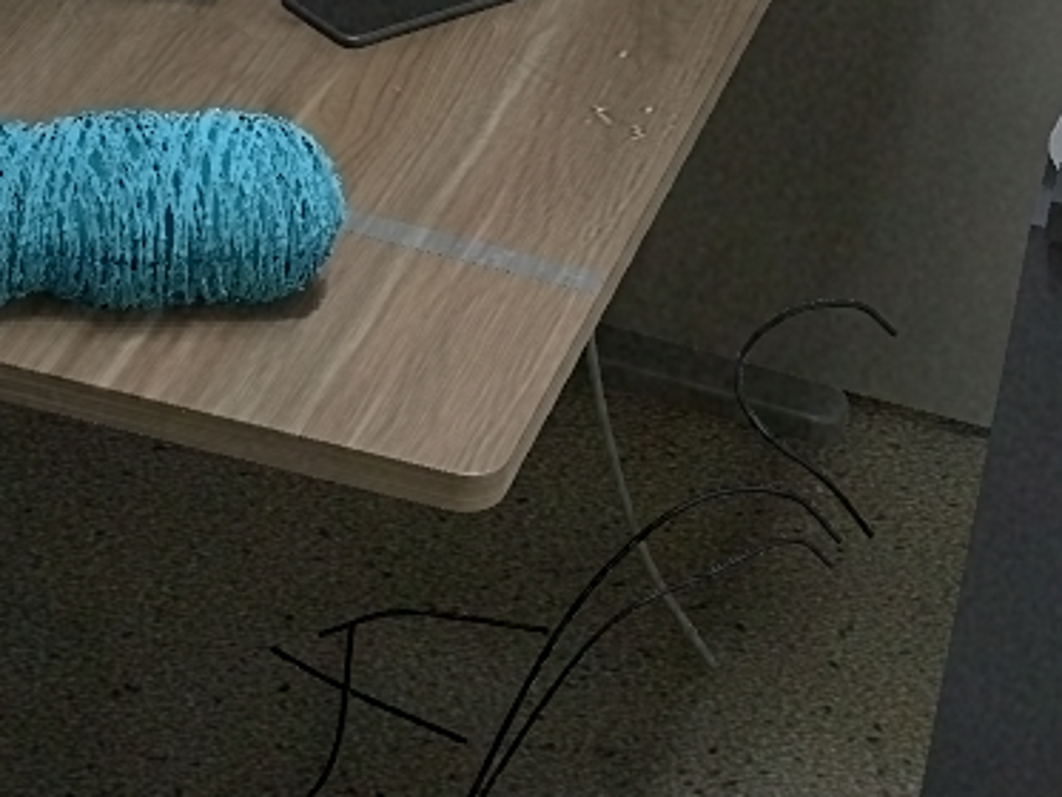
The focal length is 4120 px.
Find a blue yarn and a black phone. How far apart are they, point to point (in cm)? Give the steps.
Blue yarn: at (66, 209), depth ≈ 221.6 cm
Black phone: at (419, 1), depth ≈ 261.0 cm
Gap across the image ≈ 17.8 cm
Depth gap = 261.0 - 221.6 = 39.4 cm
Distance = √(gap across the image² + depth gap²) = √(17.8² + 39.4²) = 43.2 cm
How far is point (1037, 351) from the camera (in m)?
2.559
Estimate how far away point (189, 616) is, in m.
3.425
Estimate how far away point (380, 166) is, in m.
2.446
